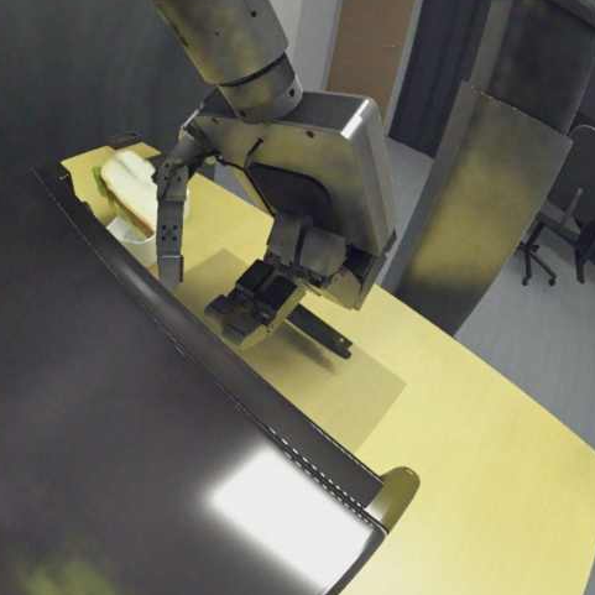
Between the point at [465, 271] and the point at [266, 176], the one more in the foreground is the point at [266, 176].
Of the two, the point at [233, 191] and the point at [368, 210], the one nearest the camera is the point at [368, 210].
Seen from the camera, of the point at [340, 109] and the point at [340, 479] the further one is the point at [340, 109].
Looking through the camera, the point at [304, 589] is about 7.6 cm away.
